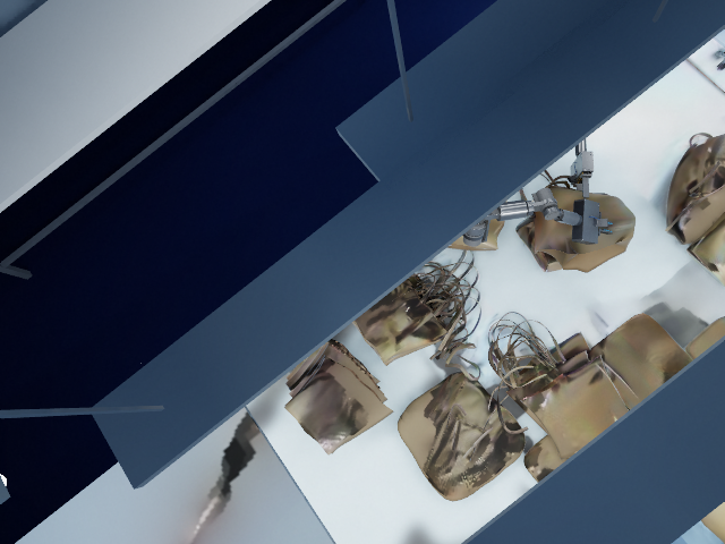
Question: How big is the depth gap between the brown straps seen at x=515, y=397 and the spot at x=598, y=95?
Answer: Approximately 1.34 meters

Question: What's the depth to the spot at x=395, y=203?
Answer: Approximately 0.89 meters

Question: The spot at x=597, y=290: more than 4 meters from the lens or not? (yes/no)
Answer: No

Question: I'd like the distance from the camera to the bulging brown bag seen at x=704, y=162.
Answer: Approximately 2.24 meters

Question: Would the spot at x=428, y=268 be more than 1 meter from the camera in this shot? (yes/no)
Answer: Yes

Question: Tell me the distance from the camera to the spot at x=534, y=426.
Answer: Approximately 2.24 meters

